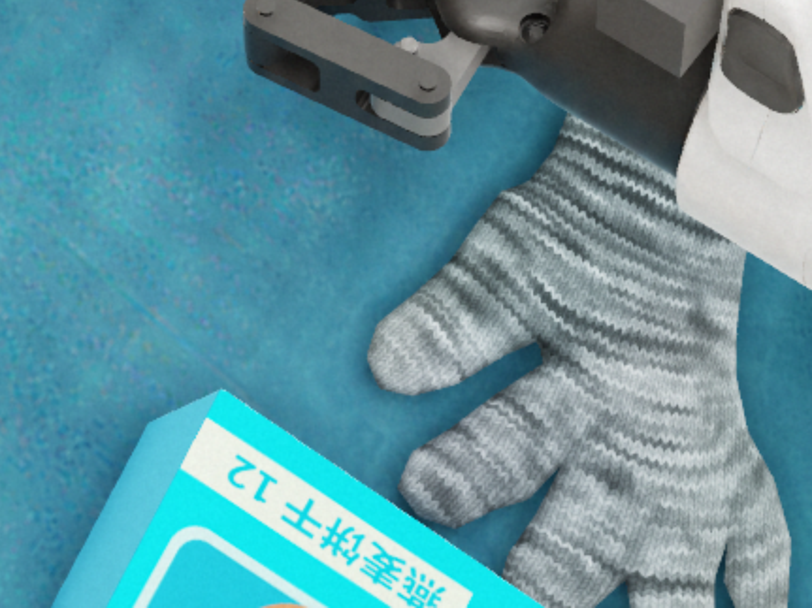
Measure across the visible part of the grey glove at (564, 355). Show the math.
Physical size ~ 12.1 cm
Edges: (536, 169), (601, 600)
Size in pixels = sqrt((601 - 536)**2 + (600 - 169)**2) = 436 px
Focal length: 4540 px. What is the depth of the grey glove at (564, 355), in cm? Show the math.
Distance from the camera = focal length * physical size / size in pixels = 4540 * 12.1 / 436 = 126.0 cm
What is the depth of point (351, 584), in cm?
116.9
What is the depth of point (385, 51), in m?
1.168
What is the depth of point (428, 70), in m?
1.165
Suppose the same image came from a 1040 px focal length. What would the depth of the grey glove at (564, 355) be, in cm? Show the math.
Distance from the camera = focal length * physical size / size in pixels = 1040 * 12.1 / 436 = 28.9 cm
